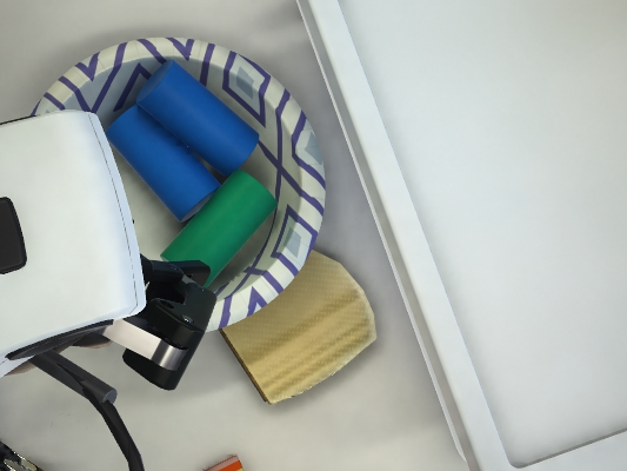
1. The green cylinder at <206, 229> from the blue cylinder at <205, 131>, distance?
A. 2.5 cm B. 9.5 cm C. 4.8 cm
C
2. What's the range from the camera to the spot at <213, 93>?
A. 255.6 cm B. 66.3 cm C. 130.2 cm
B
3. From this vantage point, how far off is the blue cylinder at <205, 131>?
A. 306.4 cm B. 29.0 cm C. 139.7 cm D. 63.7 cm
D
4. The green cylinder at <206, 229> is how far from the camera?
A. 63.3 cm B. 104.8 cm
A
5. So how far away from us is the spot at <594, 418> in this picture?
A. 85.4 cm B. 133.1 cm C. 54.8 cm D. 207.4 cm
C
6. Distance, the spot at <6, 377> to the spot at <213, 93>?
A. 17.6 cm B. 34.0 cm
A
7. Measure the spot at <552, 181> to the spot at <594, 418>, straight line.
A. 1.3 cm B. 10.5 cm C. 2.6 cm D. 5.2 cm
B
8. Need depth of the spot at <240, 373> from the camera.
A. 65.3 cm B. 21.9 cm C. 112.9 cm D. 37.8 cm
A
